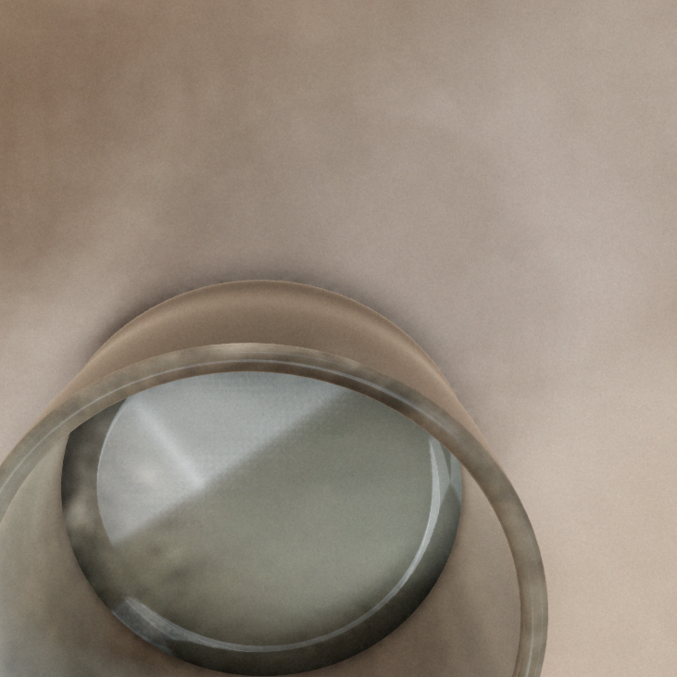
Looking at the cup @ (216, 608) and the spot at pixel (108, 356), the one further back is the cup @ (216, 608).
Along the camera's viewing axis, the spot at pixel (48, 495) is 118 mm out.
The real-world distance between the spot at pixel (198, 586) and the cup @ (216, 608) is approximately 4 mm.
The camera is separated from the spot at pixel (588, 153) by 128 mm.
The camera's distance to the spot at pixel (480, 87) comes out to 125 mm.
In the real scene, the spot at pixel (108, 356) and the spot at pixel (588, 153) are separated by 67 mm, point to point.
